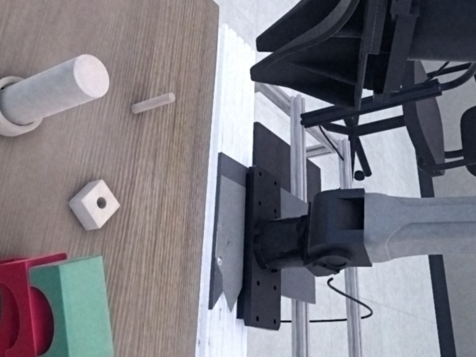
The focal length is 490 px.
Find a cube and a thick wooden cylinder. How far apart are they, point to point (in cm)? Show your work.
Cube: pixel (93, 202), depth ≈ 39.4 cm
Thick wooden cylinder: pixel (45, 99), depth ≈ 32.5 cm
Difference in the image plane ≈ 7.8 cm
Depth difference = 39.4 - 32.5 = 6.9 cm
Total distance = √(difference in the image plane² + depth difference²) = √(7.8² + 6.9²) = 10.4 cm
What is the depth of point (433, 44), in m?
0.293
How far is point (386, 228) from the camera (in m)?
0.511
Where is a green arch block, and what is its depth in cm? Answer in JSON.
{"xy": [86, 310], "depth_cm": 28.3}
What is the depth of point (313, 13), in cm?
34.1
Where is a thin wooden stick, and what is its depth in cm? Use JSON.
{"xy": [153, 102], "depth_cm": 46.3}
